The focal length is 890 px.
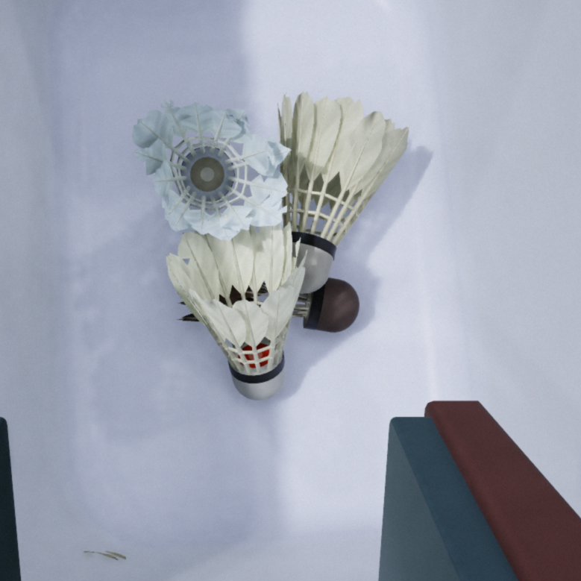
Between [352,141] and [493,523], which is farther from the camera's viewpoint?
[352,141]

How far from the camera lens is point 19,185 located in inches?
14.30

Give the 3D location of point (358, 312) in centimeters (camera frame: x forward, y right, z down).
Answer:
(42.8, 3.2, 1.1)

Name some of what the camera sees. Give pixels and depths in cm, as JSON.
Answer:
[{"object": "white shuttlecock", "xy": [208, 162], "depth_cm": 42.9}]

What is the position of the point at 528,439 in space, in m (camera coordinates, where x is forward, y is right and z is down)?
(0.371, 0.098, 0.062)

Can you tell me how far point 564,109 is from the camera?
0.34m

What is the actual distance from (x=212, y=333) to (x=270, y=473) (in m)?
0.08

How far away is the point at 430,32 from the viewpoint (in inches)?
17.99

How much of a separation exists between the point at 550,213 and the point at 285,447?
0.545ft

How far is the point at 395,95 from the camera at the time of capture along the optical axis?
0.47 meters

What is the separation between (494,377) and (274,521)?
12.1 centimetres

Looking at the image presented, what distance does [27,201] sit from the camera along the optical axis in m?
0.37

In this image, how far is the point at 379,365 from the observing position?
439 mm

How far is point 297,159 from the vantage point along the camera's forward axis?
1.351ft

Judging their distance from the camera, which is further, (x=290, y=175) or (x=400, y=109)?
(x=400, y=109)

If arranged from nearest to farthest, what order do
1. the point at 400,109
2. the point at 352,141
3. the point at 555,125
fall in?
the point at 555,125 → the point at 352,141 → the point at 400,109

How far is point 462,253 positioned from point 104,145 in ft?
0.62

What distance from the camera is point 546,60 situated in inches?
13.79
